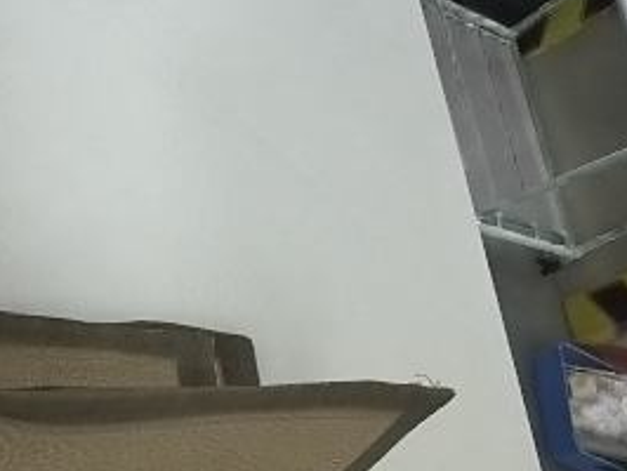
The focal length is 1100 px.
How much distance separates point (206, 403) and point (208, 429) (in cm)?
1.3

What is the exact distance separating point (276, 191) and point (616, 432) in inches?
67.11

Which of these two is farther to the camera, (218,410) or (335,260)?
(335,260)

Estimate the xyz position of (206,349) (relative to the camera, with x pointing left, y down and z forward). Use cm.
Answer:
(3.8, 4.0, 38.4)

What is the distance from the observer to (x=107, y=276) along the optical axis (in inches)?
14.69

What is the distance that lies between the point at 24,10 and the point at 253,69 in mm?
116

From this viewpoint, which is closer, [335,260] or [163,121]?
[163,121]

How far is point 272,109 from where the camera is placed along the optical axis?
47.6 cm

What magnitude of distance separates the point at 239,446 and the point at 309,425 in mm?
22

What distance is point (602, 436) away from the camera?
6.633ft

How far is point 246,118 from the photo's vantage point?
1.511 feet

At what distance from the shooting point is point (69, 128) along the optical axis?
0.387 metres

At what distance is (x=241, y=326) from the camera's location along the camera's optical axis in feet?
1.346

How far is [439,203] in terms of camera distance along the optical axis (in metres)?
0.541

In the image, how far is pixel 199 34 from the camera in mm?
461

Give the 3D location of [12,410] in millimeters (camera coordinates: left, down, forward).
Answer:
(62, 36, 224)

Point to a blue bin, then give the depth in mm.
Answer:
(564,448), 1981 mm

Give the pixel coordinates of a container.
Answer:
(621, 453)
